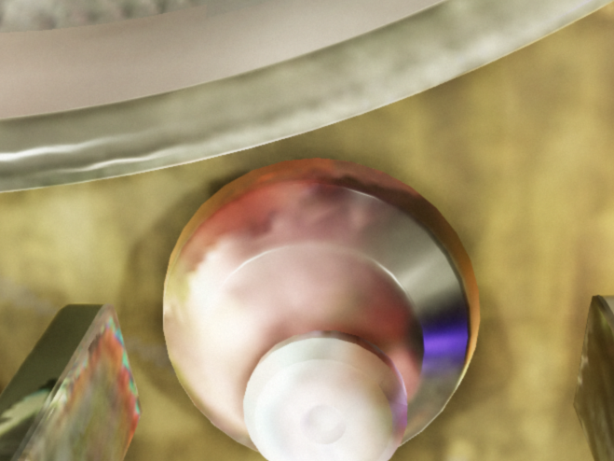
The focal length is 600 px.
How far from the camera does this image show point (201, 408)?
0.091m

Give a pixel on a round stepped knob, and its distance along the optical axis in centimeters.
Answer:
(319, 309), 7.9 centimeters

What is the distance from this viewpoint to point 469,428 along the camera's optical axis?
0.351ft

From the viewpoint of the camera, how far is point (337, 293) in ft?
0.257

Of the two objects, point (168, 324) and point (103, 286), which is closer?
point (168, 324)

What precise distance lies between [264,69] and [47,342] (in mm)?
44

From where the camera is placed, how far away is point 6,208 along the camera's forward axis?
4.24 inches

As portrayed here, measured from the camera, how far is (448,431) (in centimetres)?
10.8

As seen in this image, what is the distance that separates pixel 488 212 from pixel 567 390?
3.6cm

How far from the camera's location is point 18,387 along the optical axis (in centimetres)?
6.9

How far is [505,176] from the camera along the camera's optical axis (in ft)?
0.309

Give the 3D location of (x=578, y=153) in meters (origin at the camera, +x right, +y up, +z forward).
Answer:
(0.043, 0.012, 0.092)

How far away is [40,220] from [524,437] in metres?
0.093

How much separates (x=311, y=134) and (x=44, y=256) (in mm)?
51

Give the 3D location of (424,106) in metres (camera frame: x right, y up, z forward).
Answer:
(0.018, 0.019, 0.093)

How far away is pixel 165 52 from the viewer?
6.3cm

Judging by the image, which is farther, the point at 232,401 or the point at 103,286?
the point at 103,286
